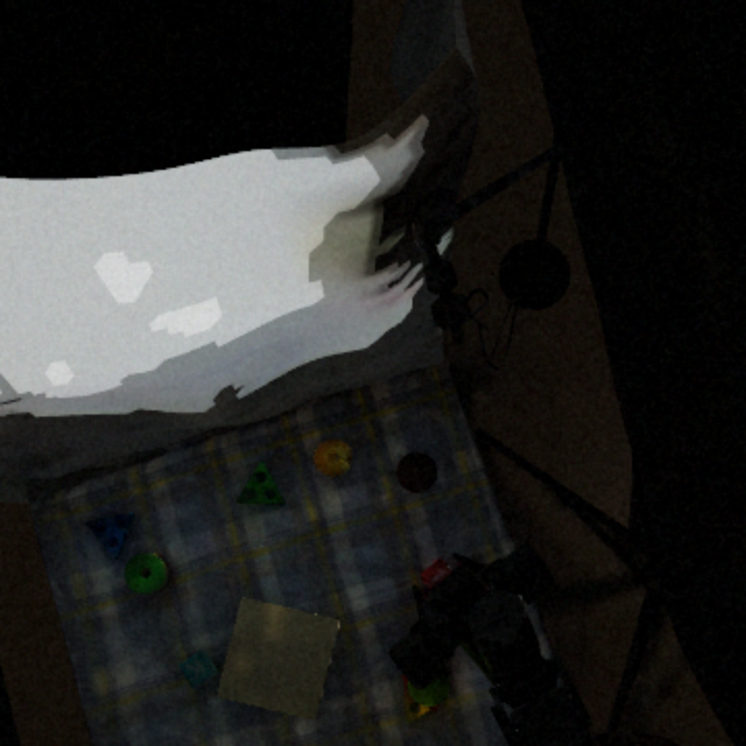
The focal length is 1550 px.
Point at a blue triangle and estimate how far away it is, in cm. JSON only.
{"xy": [121, 531], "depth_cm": 172.0}
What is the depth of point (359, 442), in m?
1.74
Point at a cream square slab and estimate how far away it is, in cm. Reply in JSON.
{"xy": [293, 674], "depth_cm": 164.1}
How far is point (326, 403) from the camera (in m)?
1.75
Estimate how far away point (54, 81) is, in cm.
109.1
